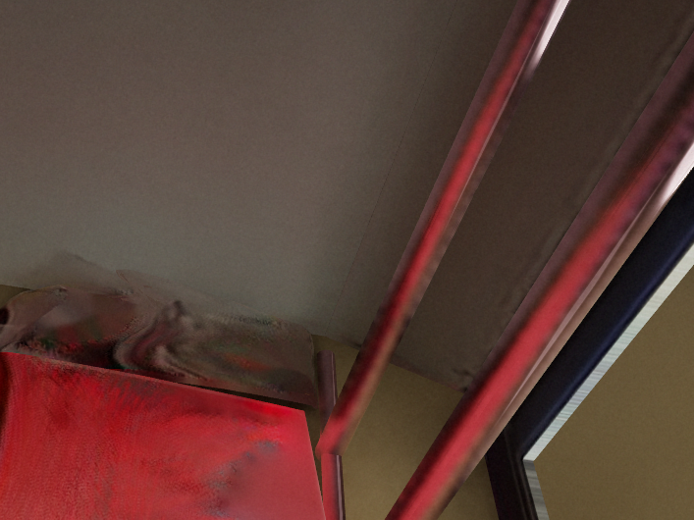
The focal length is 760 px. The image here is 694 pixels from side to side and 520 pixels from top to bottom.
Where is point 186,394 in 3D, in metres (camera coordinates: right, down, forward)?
(-0.117, 0.099, 0.545)

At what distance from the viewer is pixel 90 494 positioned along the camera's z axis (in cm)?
45.7

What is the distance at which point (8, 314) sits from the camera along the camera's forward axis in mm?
595

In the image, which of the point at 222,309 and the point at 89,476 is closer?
the point at 89,476

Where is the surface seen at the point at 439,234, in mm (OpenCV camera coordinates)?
(50, -14, 439)

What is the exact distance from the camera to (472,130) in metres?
0.399

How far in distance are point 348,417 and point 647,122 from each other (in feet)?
1.137

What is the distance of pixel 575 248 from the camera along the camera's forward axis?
0.280 m

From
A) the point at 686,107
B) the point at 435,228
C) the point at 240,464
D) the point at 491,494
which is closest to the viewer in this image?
the point at 686,107

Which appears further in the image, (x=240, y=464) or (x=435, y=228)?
(x=240, y=464)

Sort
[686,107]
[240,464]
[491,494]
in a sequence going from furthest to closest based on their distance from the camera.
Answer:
[491,494]
[240,464]
[686,107]

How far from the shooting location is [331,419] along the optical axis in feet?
1.844

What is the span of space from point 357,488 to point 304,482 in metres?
0.066

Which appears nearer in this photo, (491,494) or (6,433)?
(6,433)

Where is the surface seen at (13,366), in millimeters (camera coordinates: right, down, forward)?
(-232, 74, 506)

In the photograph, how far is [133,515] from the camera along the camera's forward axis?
0.458 metres

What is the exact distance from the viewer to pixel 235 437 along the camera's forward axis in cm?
53.4

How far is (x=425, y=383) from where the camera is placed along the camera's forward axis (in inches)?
26.87

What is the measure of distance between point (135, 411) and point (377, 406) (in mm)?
216

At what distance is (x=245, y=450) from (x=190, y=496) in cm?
5.8

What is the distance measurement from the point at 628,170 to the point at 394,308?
23.6cm

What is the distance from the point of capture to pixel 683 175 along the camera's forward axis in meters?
0.256

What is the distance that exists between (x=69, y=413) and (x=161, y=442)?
66 mm
